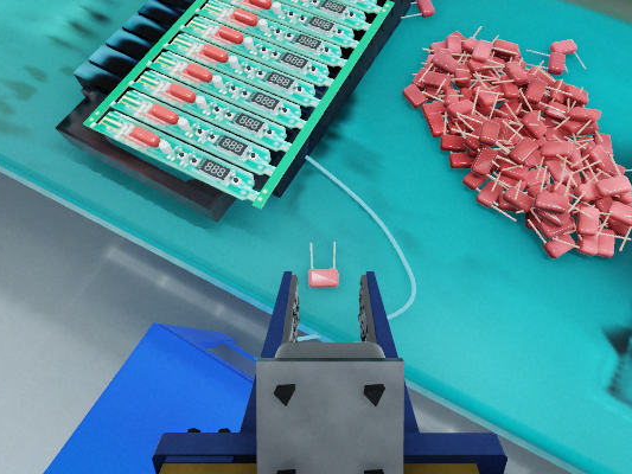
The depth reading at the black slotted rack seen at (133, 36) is 0.265 meters.
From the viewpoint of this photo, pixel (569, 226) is 0.223 meters away.
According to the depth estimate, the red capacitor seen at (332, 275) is 0.224 meters from the camera.
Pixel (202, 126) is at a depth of 0.233 meters.
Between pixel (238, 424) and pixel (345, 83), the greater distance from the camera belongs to pixel (238, 424).
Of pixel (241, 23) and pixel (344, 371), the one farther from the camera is pixel (241, 23).
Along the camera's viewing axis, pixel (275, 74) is 0.243 meters out.
